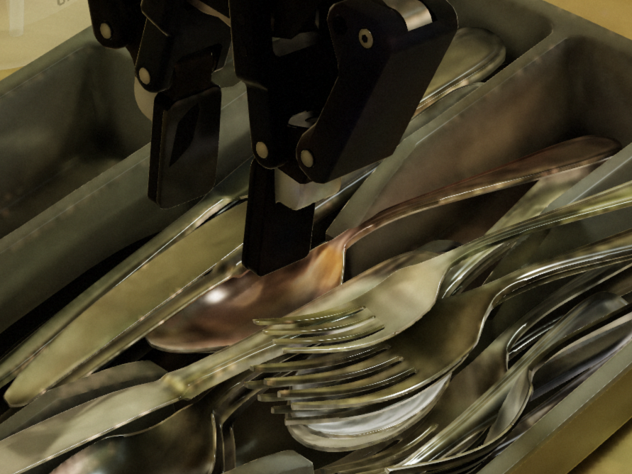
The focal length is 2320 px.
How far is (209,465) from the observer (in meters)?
0.70

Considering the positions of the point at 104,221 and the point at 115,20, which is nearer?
the point at 115,20

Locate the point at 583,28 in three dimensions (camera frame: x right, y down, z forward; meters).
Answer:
(0.096, -0.075, 0.838)

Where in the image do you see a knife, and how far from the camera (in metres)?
[196,247], 0.780 metres

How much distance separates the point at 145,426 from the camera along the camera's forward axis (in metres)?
0.73

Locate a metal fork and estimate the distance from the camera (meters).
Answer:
(387, 297), 0.738 meters

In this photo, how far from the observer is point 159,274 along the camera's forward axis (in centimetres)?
77.0

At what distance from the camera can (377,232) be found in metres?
0.79

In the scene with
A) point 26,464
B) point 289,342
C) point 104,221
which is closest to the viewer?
point 26,464

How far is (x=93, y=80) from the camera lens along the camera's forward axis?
84.8 cm

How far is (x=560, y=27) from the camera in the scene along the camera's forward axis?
83.9 cm

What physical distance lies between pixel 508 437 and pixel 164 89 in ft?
0.49

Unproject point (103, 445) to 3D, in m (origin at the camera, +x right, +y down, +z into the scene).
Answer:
(-0.065, 0.063, 0.707)

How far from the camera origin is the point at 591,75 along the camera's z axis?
0.84 metres

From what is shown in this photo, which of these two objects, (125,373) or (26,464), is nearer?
(26,464)

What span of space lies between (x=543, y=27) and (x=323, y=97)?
218 millimetres

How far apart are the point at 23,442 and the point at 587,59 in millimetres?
274

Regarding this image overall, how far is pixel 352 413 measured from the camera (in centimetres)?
70.8

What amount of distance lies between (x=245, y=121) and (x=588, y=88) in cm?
12.7
